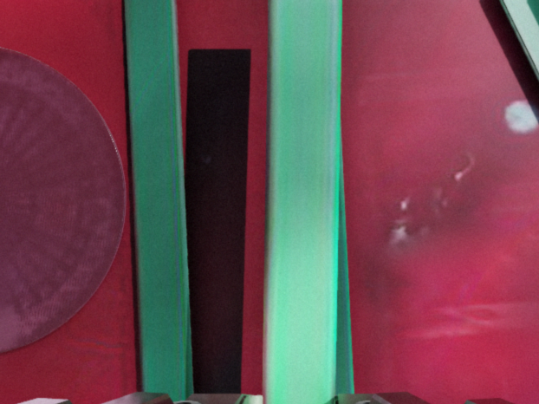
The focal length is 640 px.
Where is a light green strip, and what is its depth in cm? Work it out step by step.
Pixel: (287, 332)
Edge pixels: (264, 233), (337, 235)
Size in pixels = √((337 - 264)² + (235 - 233)²) = 73 px
Physical size ≈ 1.9 cm
Distance = focal length × physical size / size in pixels = 640 × 1.9 / 73 = 16.7 cm
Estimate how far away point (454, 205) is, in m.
0.207
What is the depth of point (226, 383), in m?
0.204
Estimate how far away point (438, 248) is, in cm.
20.7
